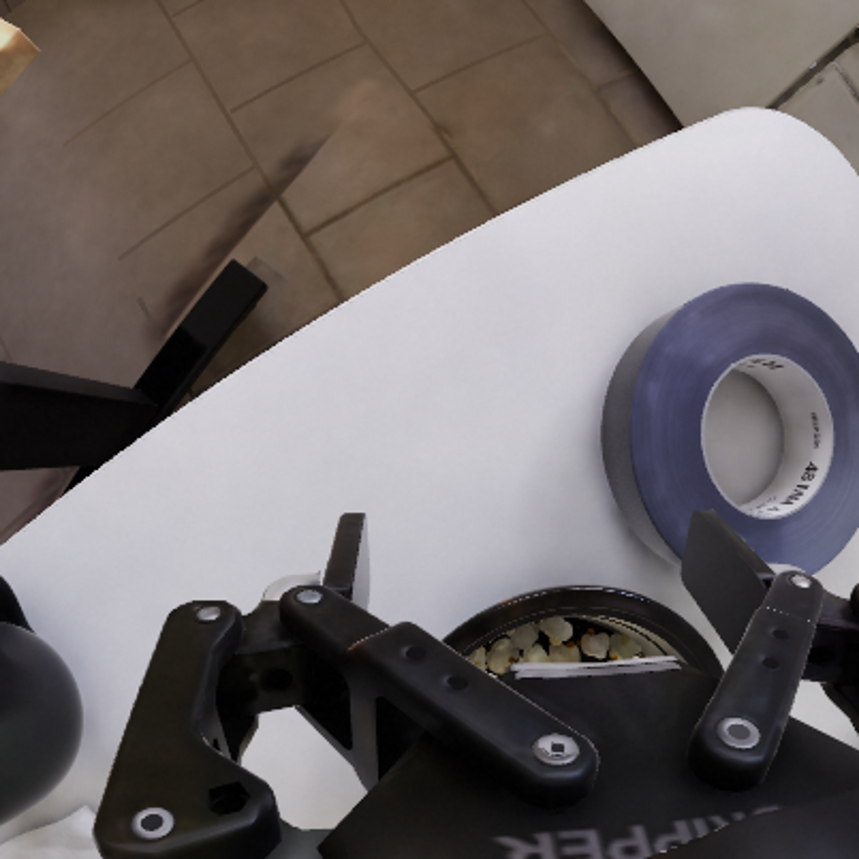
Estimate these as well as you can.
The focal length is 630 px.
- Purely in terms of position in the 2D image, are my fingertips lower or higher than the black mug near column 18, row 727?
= Higher.
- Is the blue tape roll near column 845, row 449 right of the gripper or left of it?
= right
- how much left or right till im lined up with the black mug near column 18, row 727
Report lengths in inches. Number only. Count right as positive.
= -8.6
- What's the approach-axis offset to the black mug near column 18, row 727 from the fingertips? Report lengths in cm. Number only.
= 2.5
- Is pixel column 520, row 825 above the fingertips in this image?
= No.
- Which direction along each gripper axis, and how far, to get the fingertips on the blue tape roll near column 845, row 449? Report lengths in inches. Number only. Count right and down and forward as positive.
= (+7.6, +0.5, +4.2)
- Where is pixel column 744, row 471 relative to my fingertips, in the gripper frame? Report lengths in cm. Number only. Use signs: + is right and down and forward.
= (+15.5, +4.0, +14.8)
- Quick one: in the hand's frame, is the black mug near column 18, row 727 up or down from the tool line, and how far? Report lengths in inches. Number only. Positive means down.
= +4.6
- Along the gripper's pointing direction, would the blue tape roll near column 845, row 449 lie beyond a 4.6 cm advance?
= Yes.
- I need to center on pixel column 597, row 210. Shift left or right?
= right
